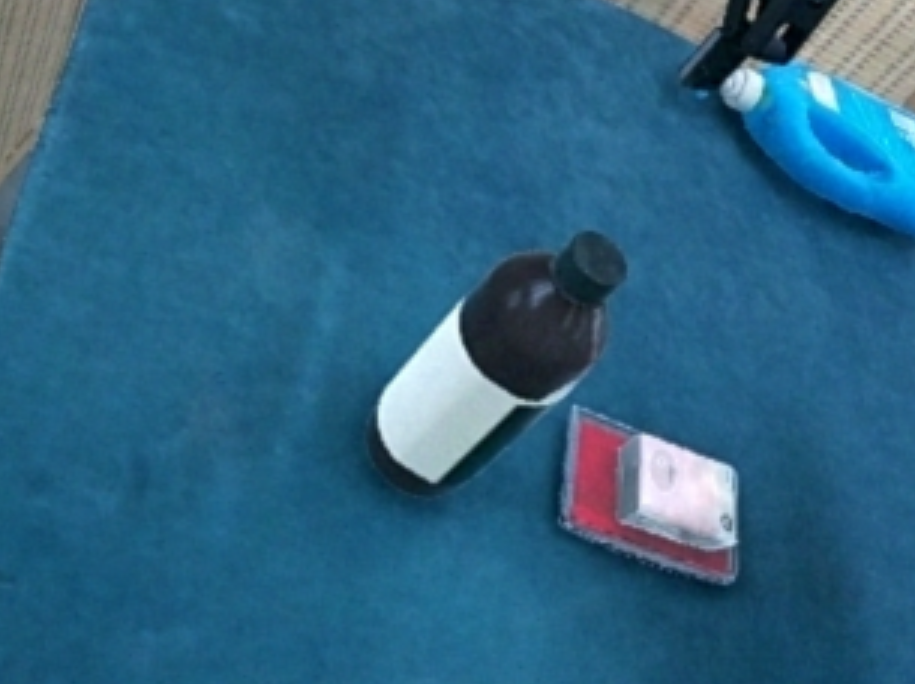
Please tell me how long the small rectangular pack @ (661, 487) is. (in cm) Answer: 7.8
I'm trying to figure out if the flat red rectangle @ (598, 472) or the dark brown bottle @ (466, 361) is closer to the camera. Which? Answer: dark brown bottle
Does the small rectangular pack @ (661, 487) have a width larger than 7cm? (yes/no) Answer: No.
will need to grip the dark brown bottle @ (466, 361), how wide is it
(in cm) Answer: 6.6
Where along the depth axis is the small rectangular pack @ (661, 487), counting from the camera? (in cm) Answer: 65.4
